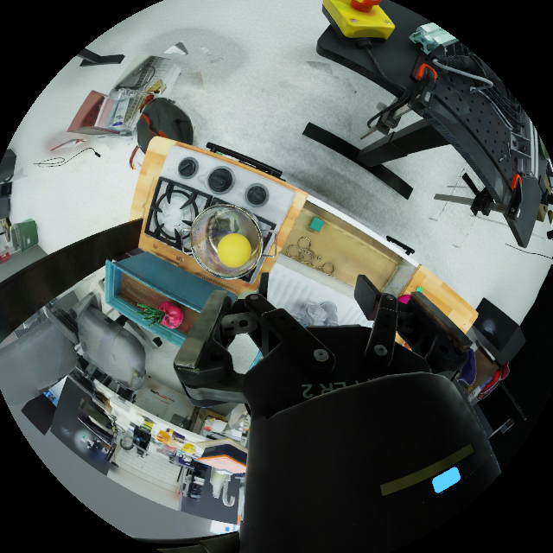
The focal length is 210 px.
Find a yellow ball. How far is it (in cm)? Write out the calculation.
Pixel: (228, 250)
Edge pixels: (222, 238), (246, 262)
Size in pixels = sqrt((246 - 222)^2 + (262 - 238)^2) = 34 px
True size ≈ 5.9 cm
Distance = focal length * true size / size in pixels = 210 * 5.9 / 34 = 36.4 cm
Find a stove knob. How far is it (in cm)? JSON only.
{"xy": [217, 178], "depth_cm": 34.4}
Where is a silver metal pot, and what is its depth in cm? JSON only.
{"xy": [224, 223], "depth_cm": 37.9}
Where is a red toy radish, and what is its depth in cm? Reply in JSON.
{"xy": [162, 312], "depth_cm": 30.4}
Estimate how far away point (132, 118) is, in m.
0.656
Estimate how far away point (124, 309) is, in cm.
32.9
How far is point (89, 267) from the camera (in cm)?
28.1
